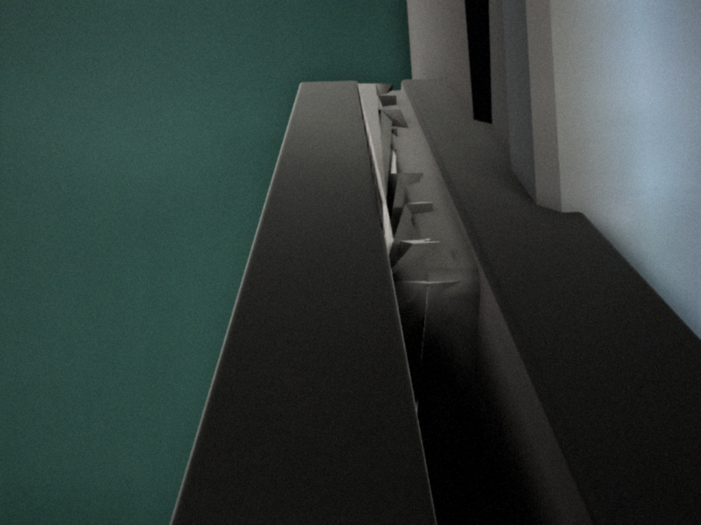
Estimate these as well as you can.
I want to know how far the spot at pixel (216, 73) is from the camera. [centimeters] Format: JSON
Answer: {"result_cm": 10.9}
What's the depth to the spot at pixel (428, 7) (centimeters)? Format: JSON
Answer: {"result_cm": 8.6}
Quick one: depth of the spot at pixel (81, 448) (centimeters)? Format: JSON
Answer: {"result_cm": 10.3}
In this photo, does the spot at pixel (33, 106) lie less than 7.1cm from the point the shot was taken from? Format: JSON
Answer: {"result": false}
